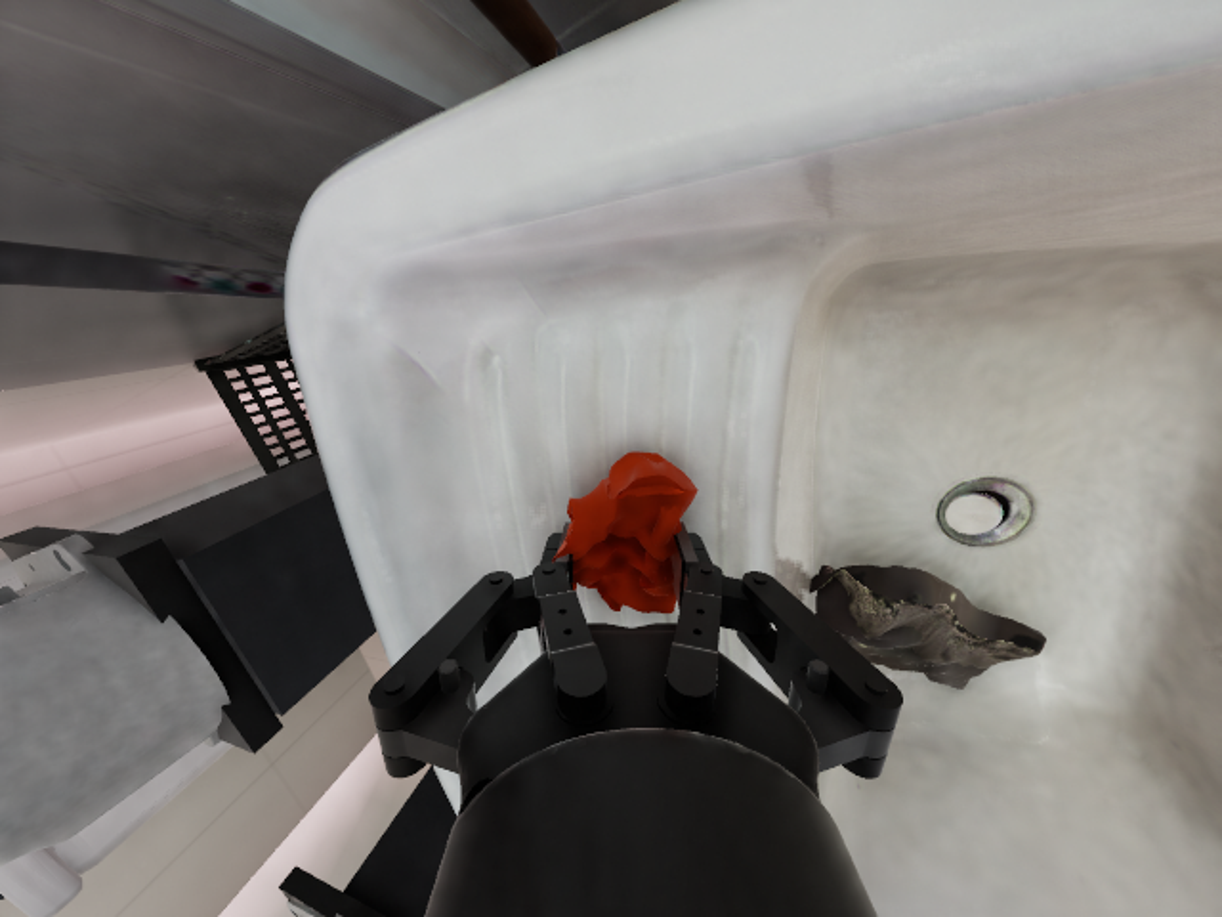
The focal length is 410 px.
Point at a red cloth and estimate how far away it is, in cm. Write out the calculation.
Location: (611, 528)
Endpoints: (571, 519), (673, 539)
Apparent size = √((673 − 571)² + (539 − 519)²) = 104 px
Actual size ≈ 4.4 cm
Distance = focal length × actual size ÷ apparent size = 410 × 4.4 ÷ 104 = 17.3 cm
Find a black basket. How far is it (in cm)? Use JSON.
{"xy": [216, 363], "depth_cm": 74.4}
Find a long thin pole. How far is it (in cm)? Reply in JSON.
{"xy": [54, 262], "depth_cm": 24.1}
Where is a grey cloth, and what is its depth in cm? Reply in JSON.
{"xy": [886, 602], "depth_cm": 32.0}
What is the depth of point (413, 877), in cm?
48.5
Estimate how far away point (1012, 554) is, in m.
0.36
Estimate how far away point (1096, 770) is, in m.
0.33
